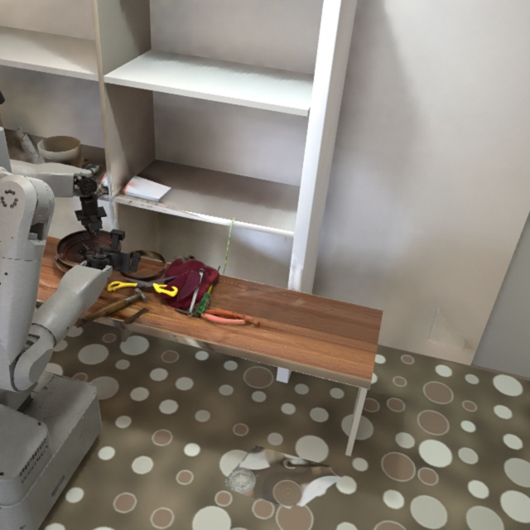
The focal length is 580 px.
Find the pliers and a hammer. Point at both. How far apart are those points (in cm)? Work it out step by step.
Pliers: at (199, 315), depth ~ 198.4 cm
Hammer: at (118, 304), depth ~ 197.8 cm
Gap in the image plane ~ 27.8 cm
Depth gap = 198.4 - 197.8 = 0.6 cm
Distance = sqrt(gap in the image plane**2 + depth gap**2) = sqrt(27.8**2 + 0.6**2) = 27.8 cm
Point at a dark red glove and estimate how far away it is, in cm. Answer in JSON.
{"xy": [183, 281], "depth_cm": 207.0}
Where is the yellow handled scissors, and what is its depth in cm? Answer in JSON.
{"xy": [157, 289], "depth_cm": 203.2}
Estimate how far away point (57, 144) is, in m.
2.297
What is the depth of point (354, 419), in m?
2.061
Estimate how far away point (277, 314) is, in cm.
203.7
